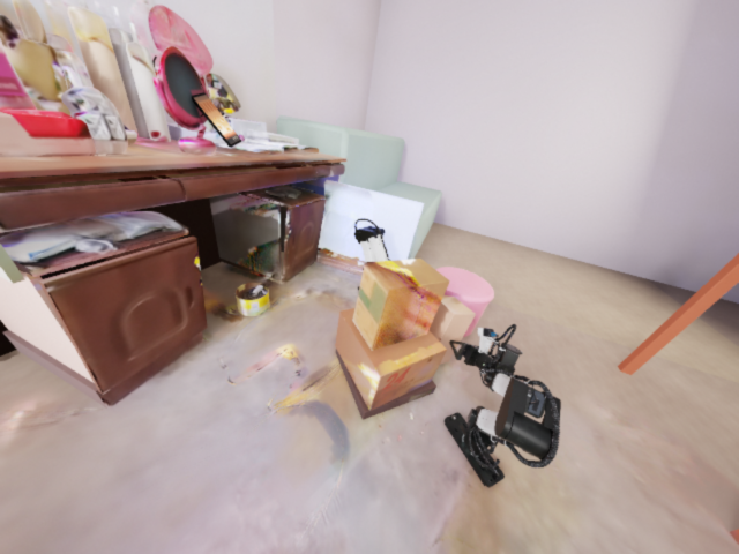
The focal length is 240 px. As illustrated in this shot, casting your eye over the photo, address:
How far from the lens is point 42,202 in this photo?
42.4 cm

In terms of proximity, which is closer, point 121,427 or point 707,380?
point 121,427

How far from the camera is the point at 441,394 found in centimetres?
91.9

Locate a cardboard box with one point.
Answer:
(385, 317)

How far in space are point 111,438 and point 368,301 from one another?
0.78m

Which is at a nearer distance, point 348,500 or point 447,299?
point 348,500

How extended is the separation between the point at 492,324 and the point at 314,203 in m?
1.18

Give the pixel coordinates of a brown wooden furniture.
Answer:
(162, 309)

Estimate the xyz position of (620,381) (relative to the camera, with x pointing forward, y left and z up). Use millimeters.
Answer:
(1133, -1183, -492)

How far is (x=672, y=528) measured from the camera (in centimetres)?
67.5

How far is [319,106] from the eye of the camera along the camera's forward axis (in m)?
1.87

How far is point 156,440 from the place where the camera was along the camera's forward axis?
0.65 m

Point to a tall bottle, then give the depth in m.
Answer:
[118, 46], 0.753 m

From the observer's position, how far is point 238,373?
85.6cm

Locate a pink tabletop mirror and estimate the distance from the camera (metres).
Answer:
(174, 77), 0.690 metres

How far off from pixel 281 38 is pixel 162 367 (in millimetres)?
1768

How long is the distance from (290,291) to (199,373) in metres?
0.56

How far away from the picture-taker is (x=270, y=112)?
146.5cm

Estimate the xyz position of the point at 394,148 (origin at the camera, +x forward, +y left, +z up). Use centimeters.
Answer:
(225.8, -23.3, 121.0)

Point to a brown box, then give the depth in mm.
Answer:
[411, 356], 757 mm

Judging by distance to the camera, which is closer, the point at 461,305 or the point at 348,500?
the point at 348,500

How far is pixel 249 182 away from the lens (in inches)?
32.16

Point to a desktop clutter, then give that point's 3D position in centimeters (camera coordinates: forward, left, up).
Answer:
(229, 100), at (105.2, 61.4, 77.1)
